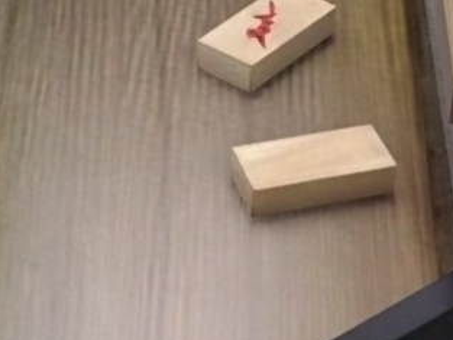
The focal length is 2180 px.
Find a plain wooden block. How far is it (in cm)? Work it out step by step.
Position in the image: (259, 172)
Endpoints: (236, 183), (392, 157)
Size in the image = √((392 − 236)² + (183 − 157)²) = 158 px
Actual size ≈ 6.4 cm
Depth = focal length × actual size / size in the image = 2180 × 6.4 / 158 = 88.3 cm
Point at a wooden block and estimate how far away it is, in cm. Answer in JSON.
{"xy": [304, 25], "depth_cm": 95.3}
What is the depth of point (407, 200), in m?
0.883
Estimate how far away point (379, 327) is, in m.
0.761
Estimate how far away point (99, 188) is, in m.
0.869
